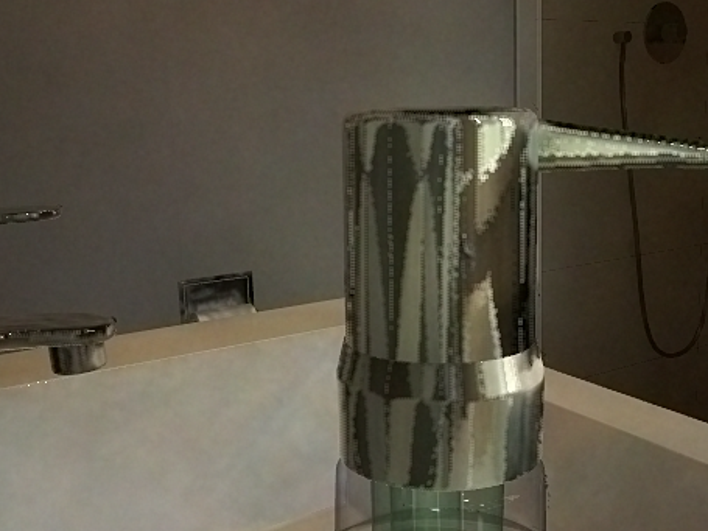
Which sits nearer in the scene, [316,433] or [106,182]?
[316,433]

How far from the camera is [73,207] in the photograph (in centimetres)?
159.5

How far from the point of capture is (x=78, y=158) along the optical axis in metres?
1.587

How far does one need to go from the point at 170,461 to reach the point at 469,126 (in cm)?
59.8

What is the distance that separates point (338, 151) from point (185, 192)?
1.111 ft

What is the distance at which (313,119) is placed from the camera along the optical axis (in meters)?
1.806

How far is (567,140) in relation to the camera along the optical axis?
4.95 inches

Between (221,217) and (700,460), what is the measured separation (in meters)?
1.362

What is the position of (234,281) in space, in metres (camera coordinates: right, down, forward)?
(-0.241, 0.031, 1.800)

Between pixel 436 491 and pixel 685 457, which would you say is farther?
pixel 685 457

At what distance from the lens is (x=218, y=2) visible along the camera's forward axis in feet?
5.486

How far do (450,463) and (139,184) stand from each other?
5.221 ft

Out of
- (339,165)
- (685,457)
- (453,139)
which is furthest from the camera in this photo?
(339,165)

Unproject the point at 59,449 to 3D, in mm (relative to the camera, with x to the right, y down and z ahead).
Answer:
(-208, 130, 641)

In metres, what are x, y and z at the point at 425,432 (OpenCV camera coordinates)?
(0.010, 0.022, 0.118)

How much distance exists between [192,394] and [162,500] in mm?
84

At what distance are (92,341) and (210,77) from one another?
137.4 cm

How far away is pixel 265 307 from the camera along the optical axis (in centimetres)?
181.2

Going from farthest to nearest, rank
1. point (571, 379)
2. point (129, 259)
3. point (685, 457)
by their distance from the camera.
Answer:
point (129, 259) → point (571, 379) → point (685, 457)

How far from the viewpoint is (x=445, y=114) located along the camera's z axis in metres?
0.113

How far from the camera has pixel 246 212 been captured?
1.761 metres

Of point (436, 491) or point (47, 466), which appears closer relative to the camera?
point (436, 491)

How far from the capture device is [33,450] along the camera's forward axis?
2.081 feet
